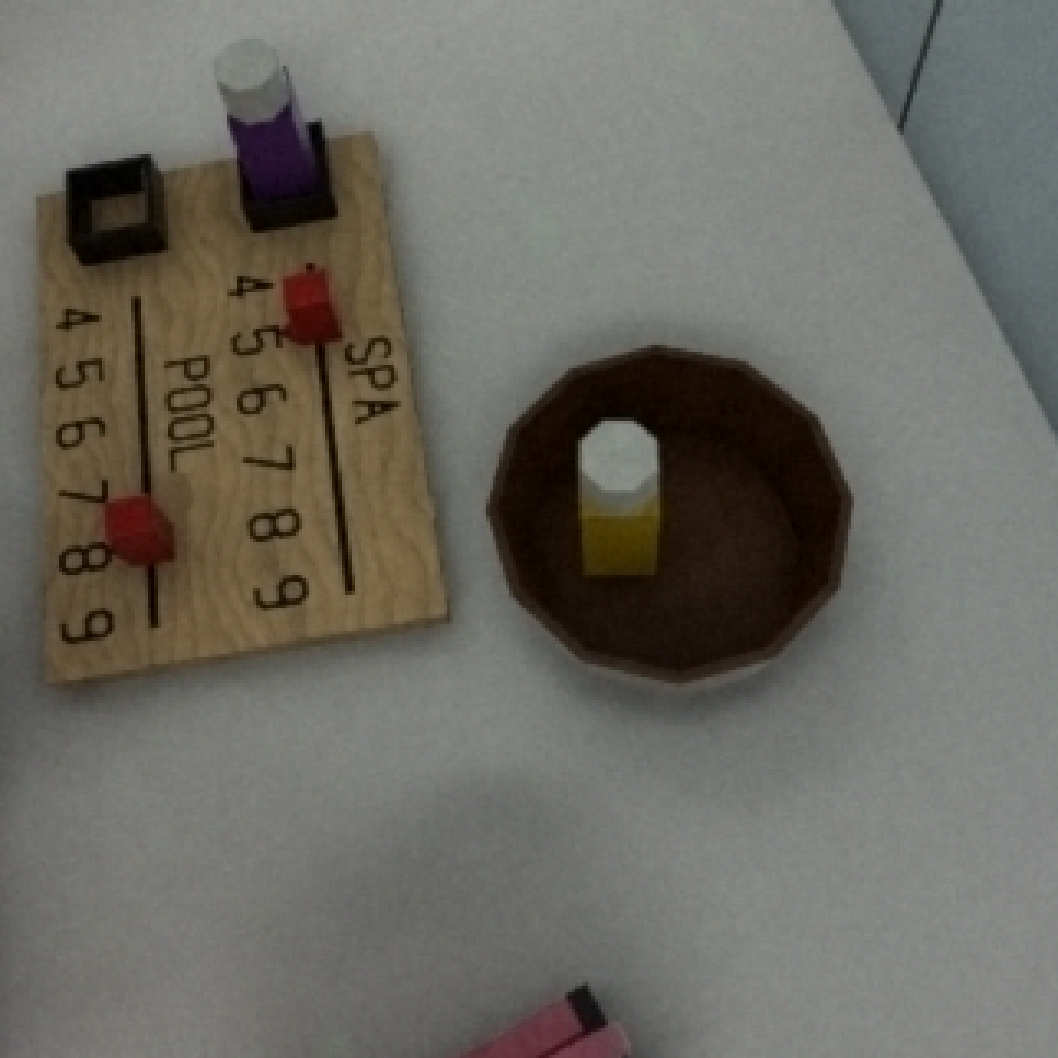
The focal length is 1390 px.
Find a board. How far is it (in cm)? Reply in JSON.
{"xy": [290, 448], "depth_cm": 42.2}
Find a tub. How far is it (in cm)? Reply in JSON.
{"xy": [731, 550], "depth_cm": 39.4}
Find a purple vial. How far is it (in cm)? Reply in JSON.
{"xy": [274, 162], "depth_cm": 43.4}
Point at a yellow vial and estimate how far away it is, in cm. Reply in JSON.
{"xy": [616, 514], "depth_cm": 35.1}
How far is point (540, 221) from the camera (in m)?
0.458
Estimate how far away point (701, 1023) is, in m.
0.347
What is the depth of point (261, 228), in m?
0.456
